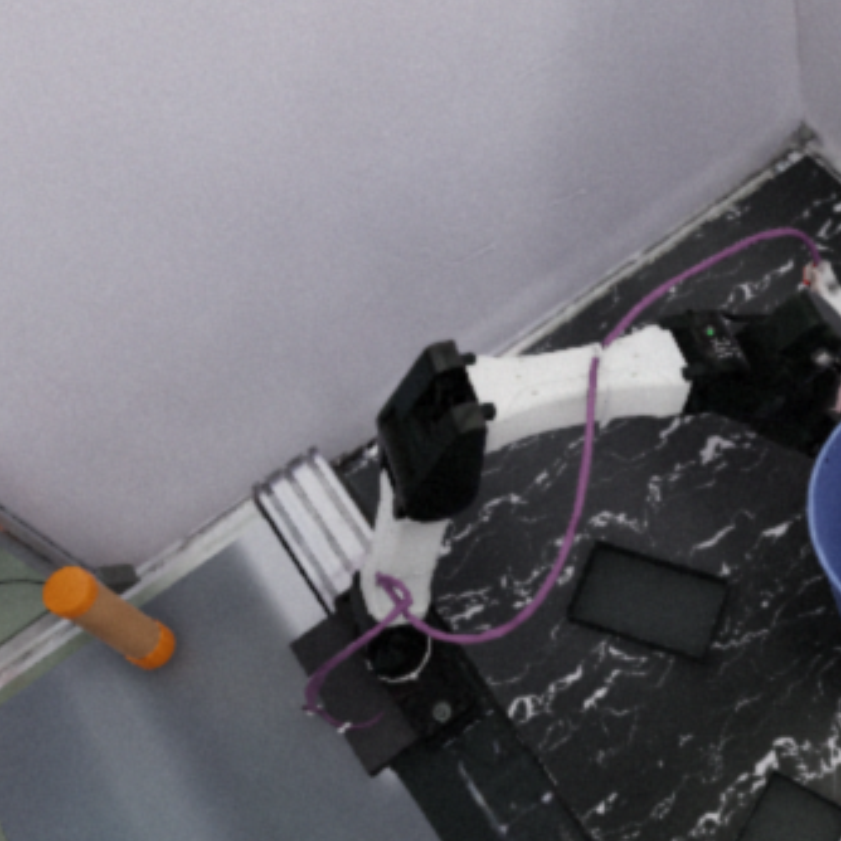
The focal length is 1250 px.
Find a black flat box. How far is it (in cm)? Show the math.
Location: (676, 615)
Opposite edges: (579, 578), (719, 622)
Apparent span = √((719 - 579)² + (622 - 578)²) = 147 px
Physical span ≈ 16.2 cm
Depth = focal length × physical span / apparent span = 1250 × 16.2 / 147 = 137.8 cm
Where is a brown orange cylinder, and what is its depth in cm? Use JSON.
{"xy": [66, 590], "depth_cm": 125.3}
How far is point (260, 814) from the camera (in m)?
1.305
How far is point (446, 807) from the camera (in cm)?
127.0
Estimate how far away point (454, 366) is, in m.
0.981
